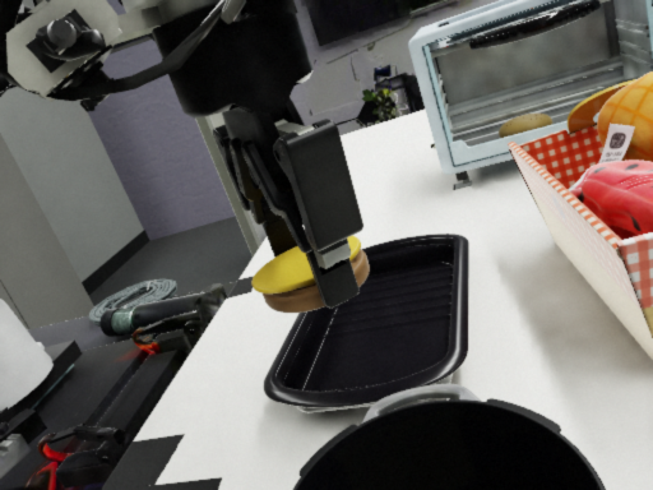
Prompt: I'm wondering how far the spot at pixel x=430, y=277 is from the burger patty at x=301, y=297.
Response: Around 24.8 cm

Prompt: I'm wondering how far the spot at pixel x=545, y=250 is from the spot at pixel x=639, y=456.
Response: Around 25.6 cm

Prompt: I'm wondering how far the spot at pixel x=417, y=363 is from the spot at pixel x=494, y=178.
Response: Around 40.9 cm

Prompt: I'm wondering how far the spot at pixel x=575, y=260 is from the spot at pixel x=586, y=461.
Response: Around 29.4 cm

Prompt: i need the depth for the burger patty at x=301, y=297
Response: Around 31.4 cm

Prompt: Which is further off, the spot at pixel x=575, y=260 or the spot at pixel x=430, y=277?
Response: The spot at pixel x=430, y=277

